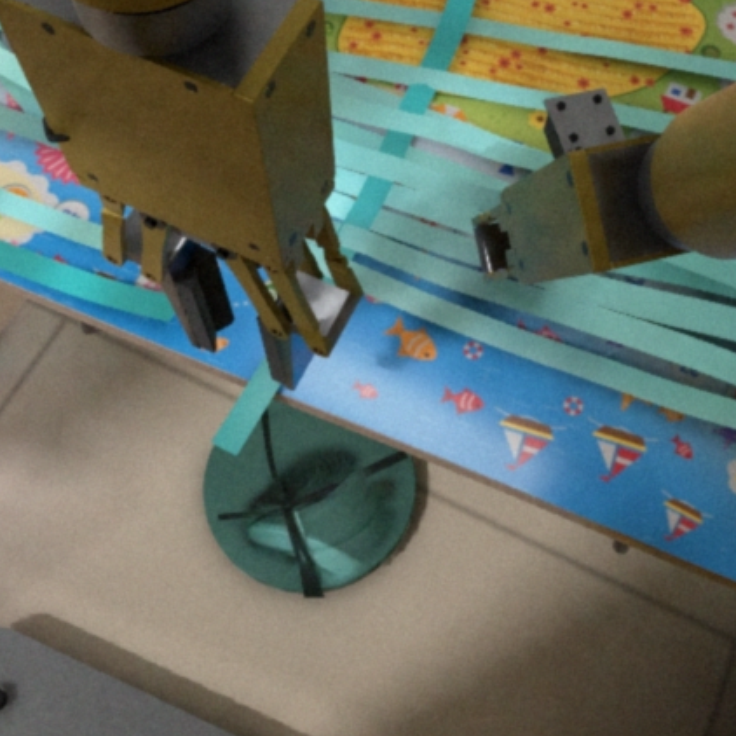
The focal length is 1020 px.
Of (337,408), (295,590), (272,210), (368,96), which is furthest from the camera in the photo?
(295,590)

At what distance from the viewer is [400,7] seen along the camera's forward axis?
25.41 inches

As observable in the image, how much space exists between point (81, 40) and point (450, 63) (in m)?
0.394

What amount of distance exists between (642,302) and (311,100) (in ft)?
1.010

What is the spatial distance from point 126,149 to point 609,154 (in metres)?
0.153

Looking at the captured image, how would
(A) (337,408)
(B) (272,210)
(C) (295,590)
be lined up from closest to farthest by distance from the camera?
1. (B) (272,210)
2. (A) (337,408)
3. (C) (295,590)

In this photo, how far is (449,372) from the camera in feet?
1.800

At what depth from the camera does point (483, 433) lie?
535mm

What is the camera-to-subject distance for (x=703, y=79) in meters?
0.629

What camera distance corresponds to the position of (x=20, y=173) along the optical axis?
594 mm

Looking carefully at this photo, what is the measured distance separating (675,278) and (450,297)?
128 mm

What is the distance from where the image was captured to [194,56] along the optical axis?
266 millimetres

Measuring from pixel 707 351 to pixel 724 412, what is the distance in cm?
3.5

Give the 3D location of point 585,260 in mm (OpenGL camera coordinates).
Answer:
(71, 35, -329)

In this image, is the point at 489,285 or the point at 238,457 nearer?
the point at 489,285

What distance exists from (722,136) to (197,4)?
138 mm

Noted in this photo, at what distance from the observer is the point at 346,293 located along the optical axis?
0.413 metres

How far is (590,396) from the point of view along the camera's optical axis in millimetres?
544

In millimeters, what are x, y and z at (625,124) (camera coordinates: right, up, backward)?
(156, 147, -604)

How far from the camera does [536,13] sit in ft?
2.127

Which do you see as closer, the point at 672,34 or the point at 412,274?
the point at 412,274

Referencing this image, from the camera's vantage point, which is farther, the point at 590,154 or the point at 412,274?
the point at 412,274

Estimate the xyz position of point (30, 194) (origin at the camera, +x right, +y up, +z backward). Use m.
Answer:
(-0.192, 0.099, -0.589)
